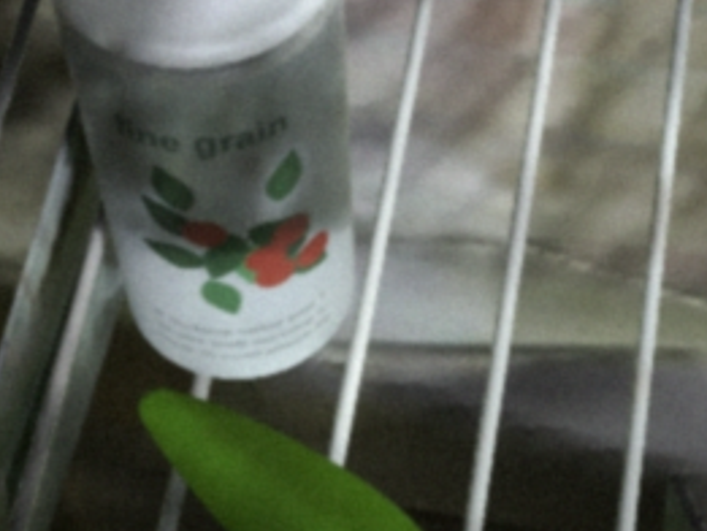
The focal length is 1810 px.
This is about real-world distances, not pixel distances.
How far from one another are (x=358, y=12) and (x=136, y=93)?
35.1 centimetres

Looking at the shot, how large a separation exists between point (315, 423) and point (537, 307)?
171mm

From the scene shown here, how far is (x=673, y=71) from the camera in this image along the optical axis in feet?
1.142

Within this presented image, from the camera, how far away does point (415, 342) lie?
77.5 cm

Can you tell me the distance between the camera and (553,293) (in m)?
0.721

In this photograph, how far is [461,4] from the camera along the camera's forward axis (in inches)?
22.91

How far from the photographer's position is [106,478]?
989 millimetres

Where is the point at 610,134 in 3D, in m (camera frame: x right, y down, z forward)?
(0.088, -0.045, 0.626)

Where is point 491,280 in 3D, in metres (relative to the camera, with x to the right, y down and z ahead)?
(0.055, 0.006, 0.721)

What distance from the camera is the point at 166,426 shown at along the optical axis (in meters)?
0.309

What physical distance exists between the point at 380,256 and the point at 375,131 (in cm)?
32.3

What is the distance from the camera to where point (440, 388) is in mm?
808

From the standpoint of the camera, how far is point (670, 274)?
2.278ft

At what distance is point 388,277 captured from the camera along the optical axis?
0.733 metres

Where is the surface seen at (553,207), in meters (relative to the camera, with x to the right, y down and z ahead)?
(0.074, -0.021, 0.669)
